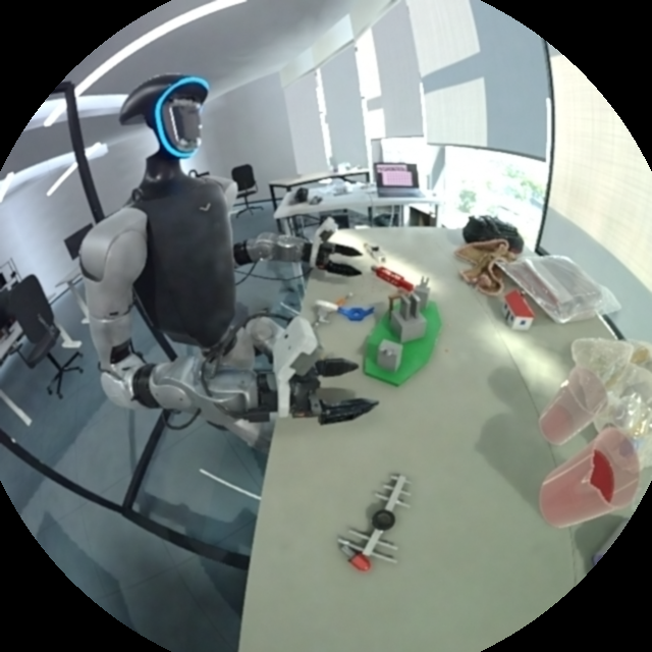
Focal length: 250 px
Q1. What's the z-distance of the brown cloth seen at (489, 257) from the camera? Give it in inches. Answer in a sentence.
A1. The z-distance from the camera to the brown cloth seen at (489, 257) is 22.0 inches.

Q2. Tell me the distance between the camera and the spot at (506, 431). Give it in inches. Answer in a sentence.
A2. From the viewpoint of this photo, the spot at (506, 431) is 10.3 inches away.

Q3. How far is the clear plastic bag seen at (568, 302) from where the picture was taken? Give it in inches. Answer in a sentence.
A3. From the viewpoint of this photo, the clear plastic bag seen at (568, 302) is 13.8 inches away.

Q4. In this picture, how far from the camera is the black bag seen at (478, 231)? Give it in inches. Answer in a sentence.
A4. From where the picture was taken, the black bag seen at (478, 231) is about 25.3 inches away.

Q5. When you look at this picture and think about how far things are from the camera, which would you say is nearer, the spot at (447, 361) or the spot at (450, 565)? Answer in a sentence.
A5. In this photo, of the spot at (447, 361) and the spot at (450, 565), the one closer to the camera is the spot at (450, 565).

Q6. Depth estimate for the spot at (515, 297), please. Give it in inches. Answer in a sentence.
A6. The range from the camera to the spot at (515, 297) is 15.8 inches.

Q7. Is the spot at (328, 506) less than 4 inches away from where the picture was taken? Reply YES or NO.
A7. NO.

